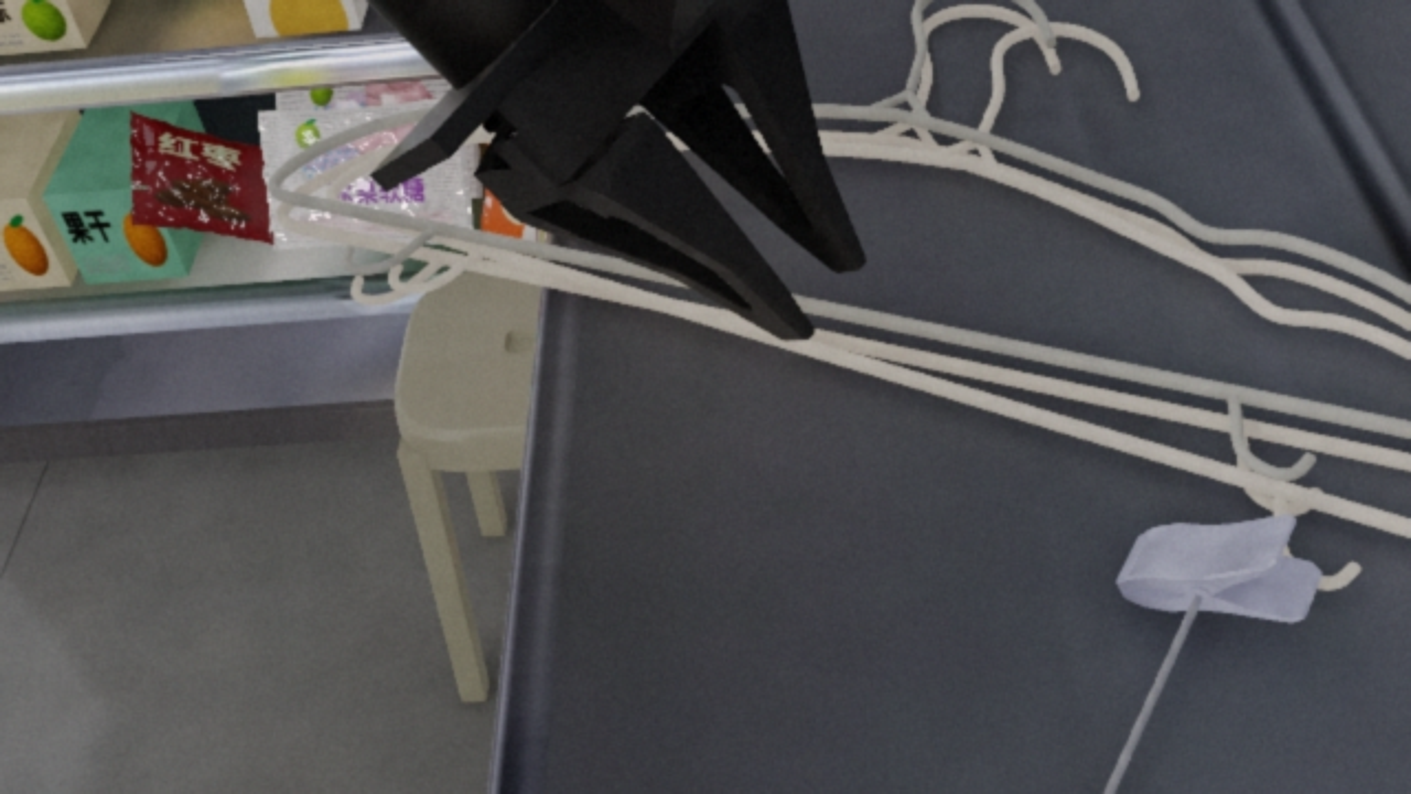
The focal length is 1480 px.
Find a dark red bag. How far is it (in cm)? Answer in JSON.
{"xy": [181, 197], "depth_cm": 173.5}
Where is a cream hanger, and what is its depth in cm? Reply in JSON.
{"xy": [1019, 349], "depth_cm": 48.1}
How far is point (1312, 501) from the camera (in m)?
0.433
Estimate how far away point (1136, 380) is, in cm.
47.0
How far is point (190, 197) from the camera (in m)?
1.733
